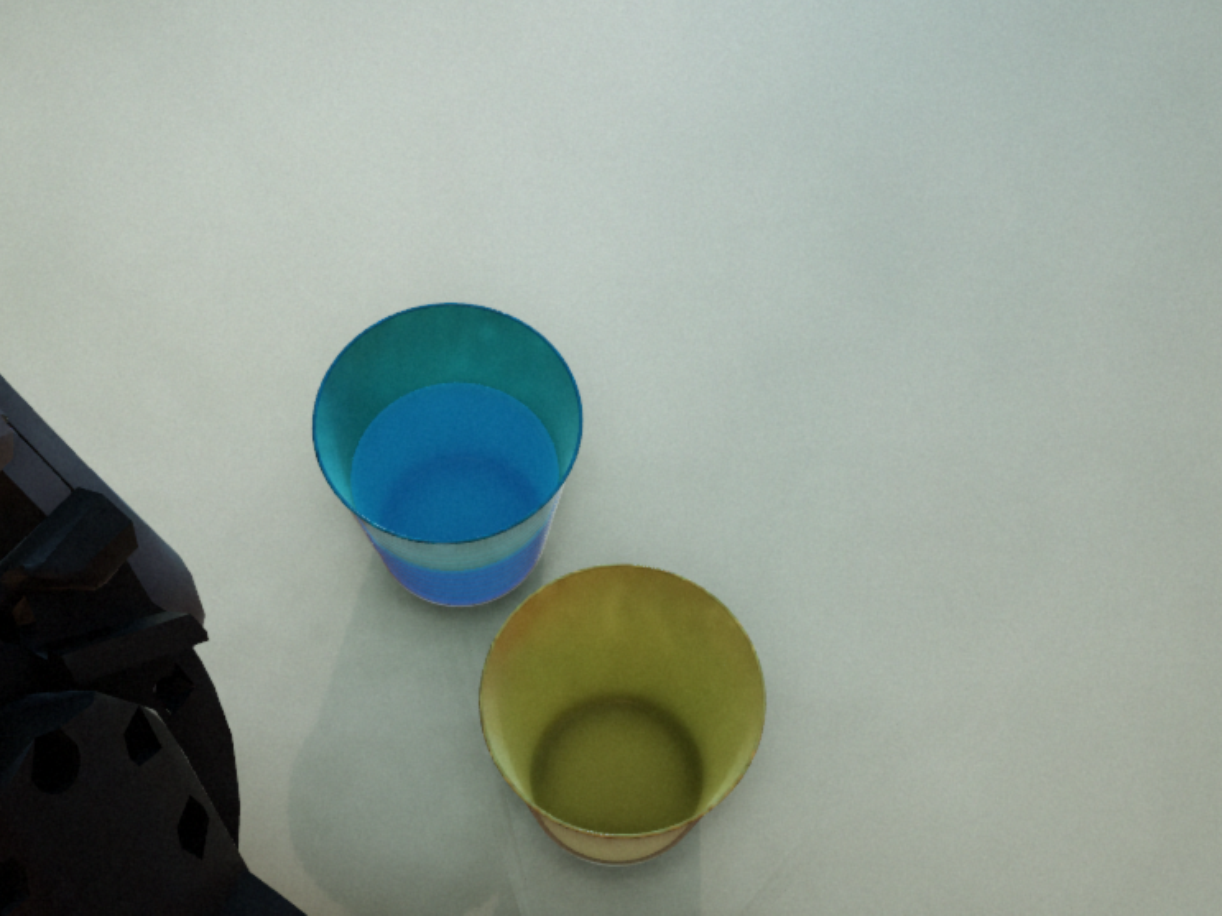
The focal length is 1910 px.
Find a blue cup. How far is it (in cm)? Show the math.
Pixel: (436, 397)
Edge pixels: (377, 322), (540, 557)
Size in pixels = sqrt((540 - 377)**2 + (557 - 322)**2) = 286 px
True size ~ 8.7 cm
Distance from the camera = focal length * true size / size in pixels = 1910 * 8.7 / 286 = 58.1 cm
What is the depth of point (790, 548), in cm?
62.1
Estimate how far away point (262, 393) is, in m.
0.636
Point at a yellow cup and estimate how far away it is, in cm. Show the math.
Pixel: (665, 719)
Edge pixels: (524, 600), (715, 805)
Size in pixels = sqrt((715 - 524)**2 + (805 - 600)**2) = 280 px
True size ~ 8.1 cm
Distance from the camera = focal length * true size / size in pixels = 1910 * 8.1 / 280 = 55.3 cm
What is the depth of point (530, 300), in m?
0.657
